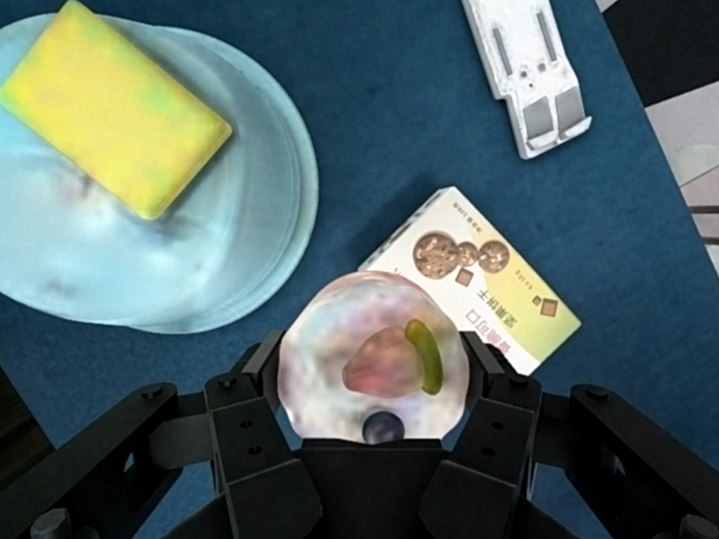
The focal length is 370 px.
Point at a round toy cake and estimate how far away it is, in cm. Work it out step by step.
Location: (405, 345)
Edges: (279, 357), (467, 357)
Span in pixels = 467 - 279 = 188 px
True span ≈ 6.4 cm
Depth = focal length · true span / span in pixels = 370 · 6.4 / 188 = 12.6 cm
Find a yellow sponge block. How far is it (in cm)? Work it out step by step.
Location: (165, 134)
Edges: (73, 162), (153, 62)
Span in pixels = √((153 - 73)² + (162 - 62)²) = 128 px
True span ≈ 7.0 cm
Depth = focal length · true span / span in pixels = 370 · 7.0 / 128 = 20.2 cm
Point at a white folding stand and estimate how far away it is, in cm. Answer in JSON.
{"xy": [542, 117], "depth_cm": 30.6}
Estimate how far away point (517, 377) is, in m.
0.10
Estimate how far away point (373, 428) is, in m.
0.12
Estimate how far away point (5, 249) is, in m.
0.22
